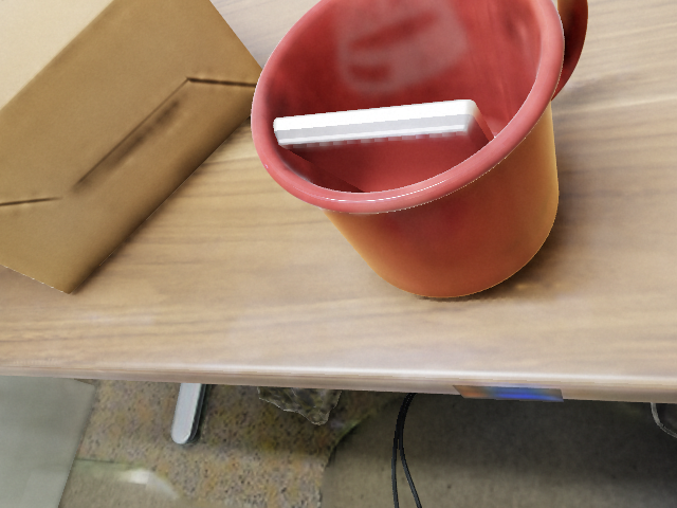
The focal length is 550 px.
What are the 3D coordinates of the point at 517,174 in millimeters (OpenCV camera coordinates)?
(49, -22, 147)

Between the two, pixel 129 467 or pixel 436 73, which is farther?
pixel 129 467

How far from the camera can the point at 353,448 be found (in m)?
1.076

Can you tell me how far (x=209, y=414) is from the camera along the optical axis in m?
1.240

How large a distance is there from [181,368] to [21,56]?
142 millimetres

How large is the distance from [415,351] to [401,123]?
9.5 cm

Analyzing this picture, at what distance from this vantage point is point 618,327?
0.174 metres

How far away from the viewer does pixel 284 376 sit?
0.218m

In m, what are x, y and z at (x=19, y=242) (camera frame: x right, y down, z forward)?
(-0.142, -0.005, 0.250)

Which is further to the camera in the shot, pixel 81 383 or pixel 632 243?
pixel 81 383

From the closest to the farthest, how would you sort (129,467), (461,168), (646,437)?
1. (461,168)
2. (646,437)
3. (129,467)

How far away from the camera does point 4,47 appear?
231 mm

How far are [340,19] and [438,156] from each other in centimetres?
6.5

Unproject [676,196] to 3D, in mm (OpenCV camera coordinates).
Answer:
(117, -20, 185)

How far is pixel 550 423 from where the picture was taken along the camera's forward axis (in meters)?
0.953

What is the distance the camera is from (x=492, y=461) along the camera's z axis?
965mm

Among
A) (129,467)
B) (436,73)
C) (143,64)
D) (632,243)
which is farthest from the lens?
(129,467)

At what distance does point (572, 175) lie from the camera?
203mm

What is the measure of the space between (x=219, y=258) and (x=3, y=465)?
1215 mm

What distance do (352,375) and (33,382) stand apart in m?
1.272

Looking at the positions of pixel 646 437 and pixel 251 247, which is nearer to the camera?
pixel 251 247

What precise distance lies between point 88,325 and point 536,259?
210mm

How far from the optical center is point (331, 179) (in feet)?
0.667
